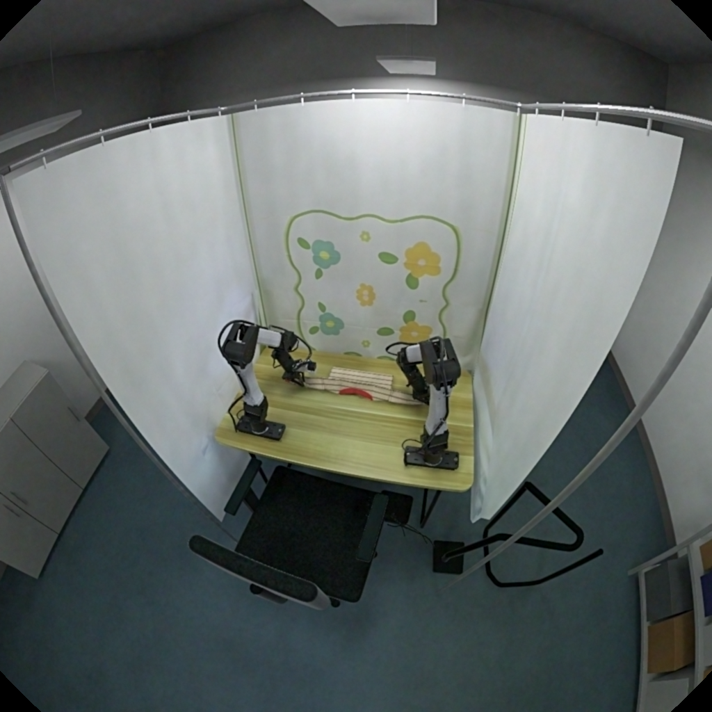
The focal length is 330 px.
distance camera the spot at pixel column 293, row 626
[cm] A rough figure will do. About 120 centimetres.
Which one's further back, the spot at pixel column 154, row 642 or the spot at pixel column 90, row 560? The spot at pixel column 90, row 560.
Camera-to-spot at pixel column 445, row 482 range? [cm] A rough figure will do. About 106 centimetres.
